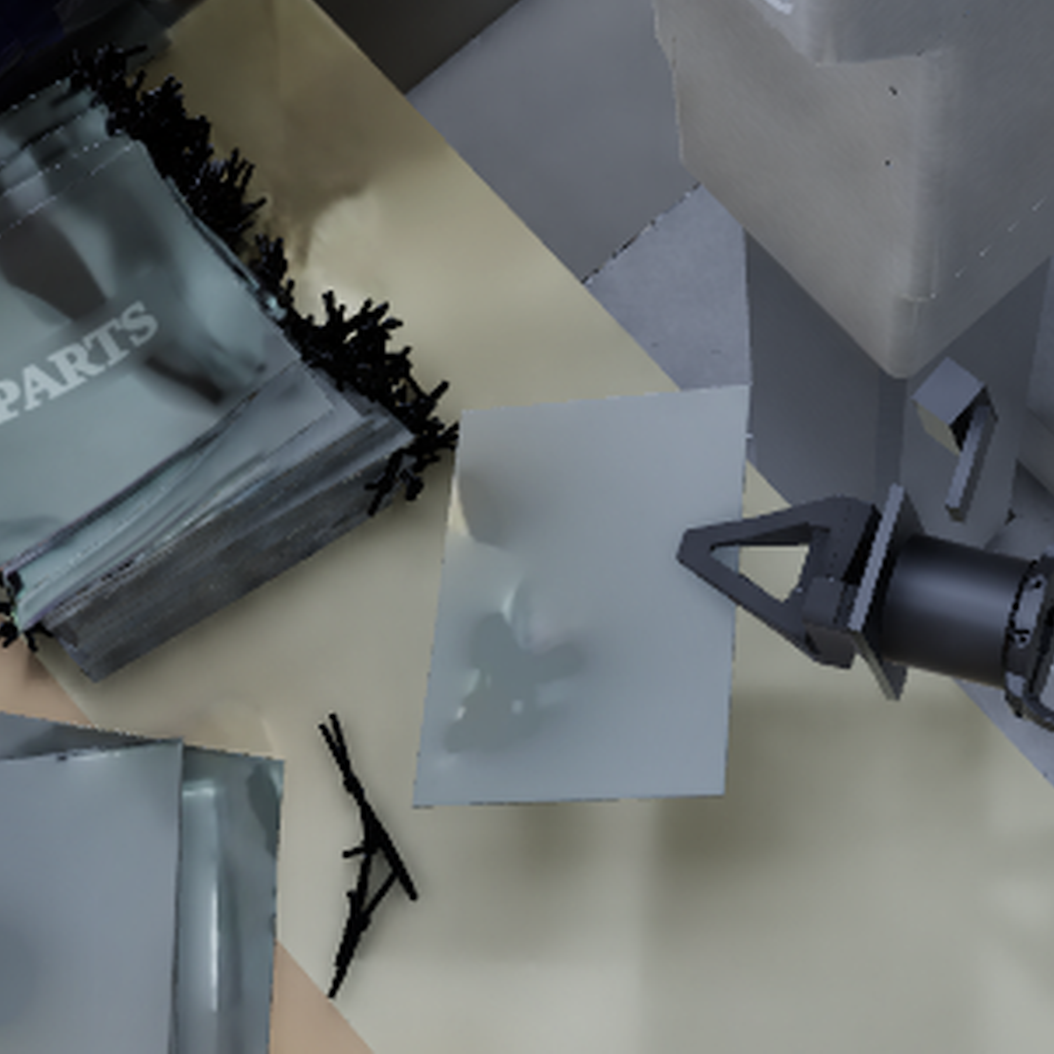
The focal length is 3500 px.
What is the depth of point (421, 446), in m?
1.685
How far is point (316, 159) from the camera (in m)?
1.797
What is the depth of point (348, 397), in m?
1.635
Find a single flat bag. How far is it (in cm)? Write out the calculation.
Position in the image: (544, 502)
Edges: (569, 801), (594, 399)
Apparent span = √((594 − 569)² + (801 − 399)²) = 403 px
Physical span ≈ 18.3 cm
Depth = focal length × physical span / apparent span = 3500 × 18.3 / 403 = 158.9 cm
